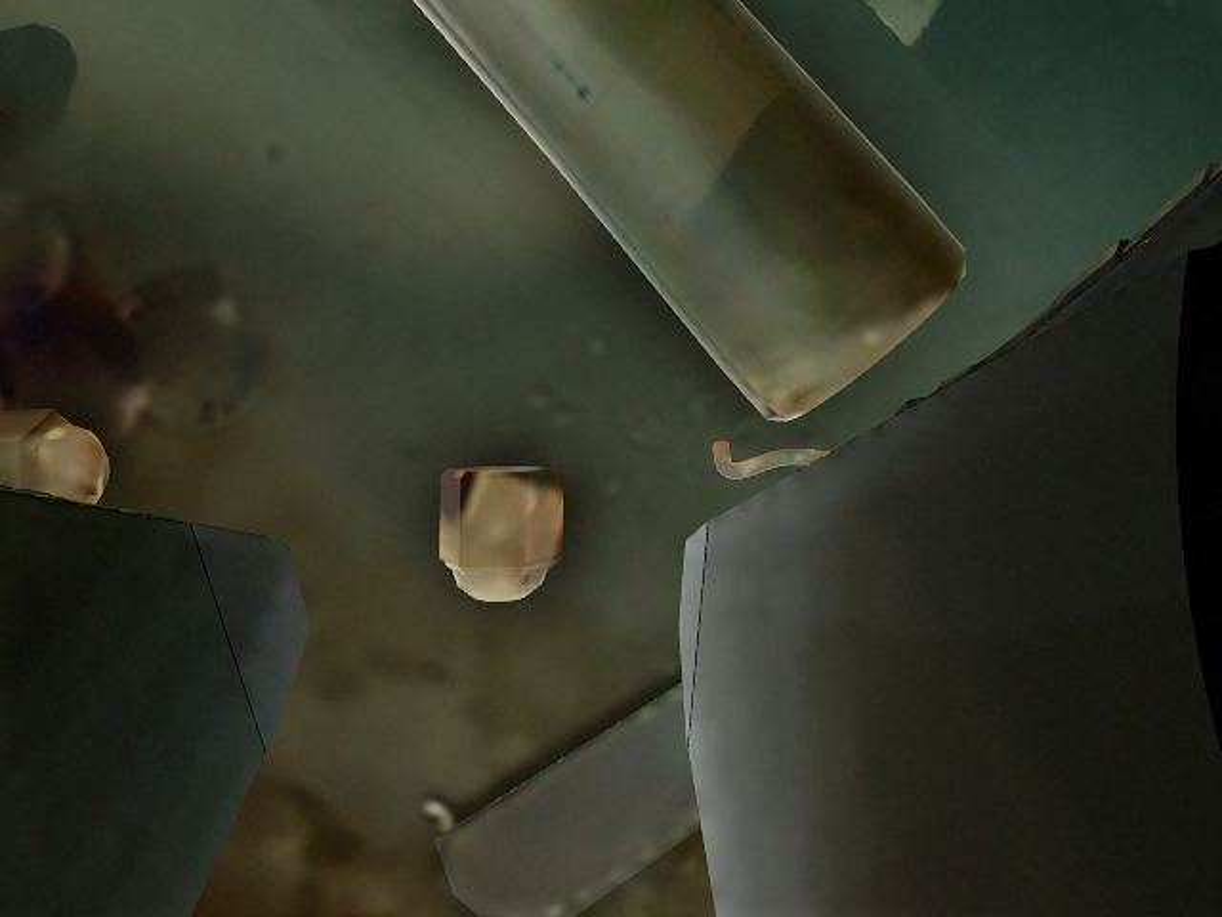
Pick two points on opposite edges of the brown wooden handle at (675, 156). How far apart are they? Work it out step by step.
Physical size ≈ 3.3 cm
Endpoints: (599, 220), (792, 59)
Size in the image = √((792 − 599)² + (220 − 59)²) = 251 px
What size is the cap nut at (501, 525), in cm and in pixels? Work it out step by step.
Physical size ≈ 2.1 cm
Endpoints: (501, 466), (501, 601)
Size in the image = 601 − 466 = 135 px
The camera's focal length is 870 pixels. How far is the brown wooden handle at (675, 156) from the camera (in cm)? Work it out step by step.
Distance from the camera = focal length × physical size ÷ size in the image = 870 × 3.3 ÷ 251 = 11.4 cm
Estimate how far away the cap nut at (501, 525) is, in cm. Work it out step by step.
Distance from the camera = focal length × physical size ÷ size in the image = 870 × 2.1 ÷ 135 = 13.5 cm
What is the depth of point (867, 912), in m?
0.031
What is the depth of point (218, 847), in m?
0.067
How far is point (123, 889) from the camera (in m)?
0.055
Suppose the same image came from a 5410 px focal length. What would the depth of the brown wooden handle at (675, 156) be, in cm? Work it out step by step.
Distance from the camera = focal length × physical size ÷ size in the image = 5410 × 3.3 ÷ 251 = 71.1 cm
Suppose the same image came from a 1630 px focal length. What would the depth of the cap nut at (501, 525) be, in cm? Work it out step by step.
Distance from the camera = focal length × physical size ÷ size in the image = 1630 × 2.1 ÷ 135 = 25.4 cm
